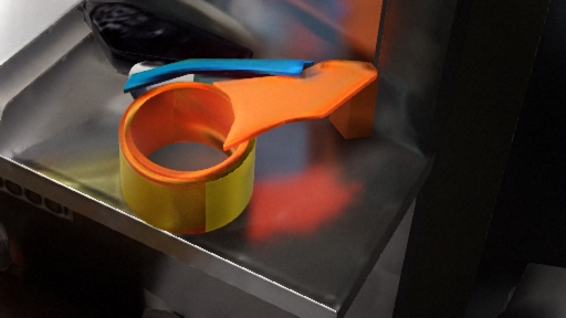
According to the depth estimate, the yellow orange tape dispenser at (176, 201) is 90 cm from the camera.
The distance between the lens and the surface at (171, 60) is 100 cm.
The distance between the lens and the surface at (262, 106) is 93 cm.
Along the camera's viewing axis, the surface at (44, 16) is 100 cm out.
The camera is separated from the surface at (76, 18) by 104 cm.
